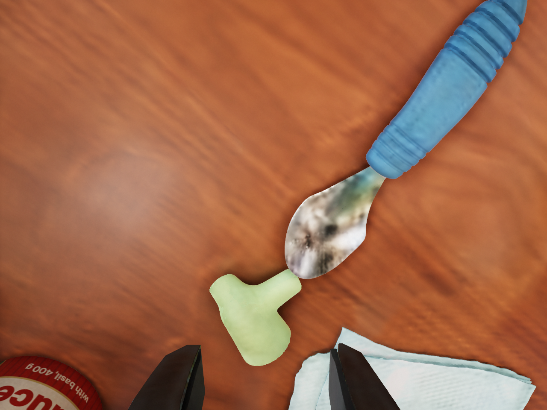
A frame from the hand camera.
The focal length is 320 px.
- Describe the move, relative to the hand, that would put the fingertips at the blue handled spoon @ 446,103. Use cm.
= 6.4 to the right, 10.0 up and 1.4 forward
- Homework: in the wrist camera image, how far above or below the gripper axis is point 330,150, in cm?
= 8.2 up
- What planar move lines the claw up with point 294,30, no forward motion, in cm?
= 1.0 to the right and 12.7 up
